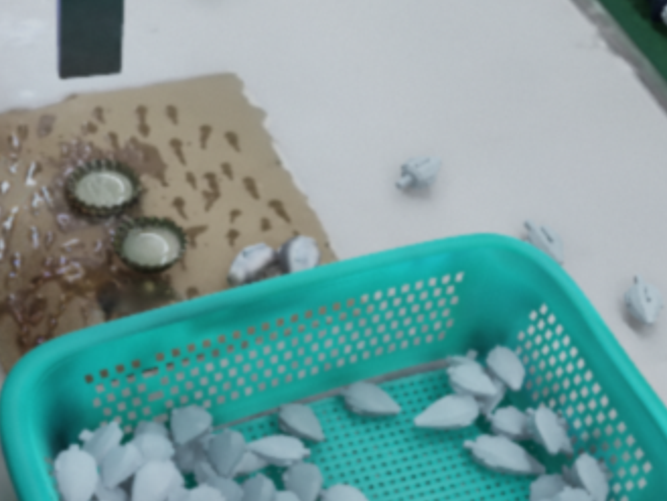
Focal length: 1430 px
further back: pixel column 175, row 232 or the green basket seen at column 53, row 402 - pixel column 175, row 232
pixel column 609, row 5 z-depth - 80.2 cm
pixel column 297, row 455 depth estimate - 53.1 cm
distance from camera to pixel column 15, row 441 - 46.5 cm
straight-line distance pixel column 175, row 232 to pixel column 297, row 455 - 12.8 cm
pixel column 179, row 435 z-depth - 52.0 cm
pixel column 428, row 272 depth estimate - 55.6 cm
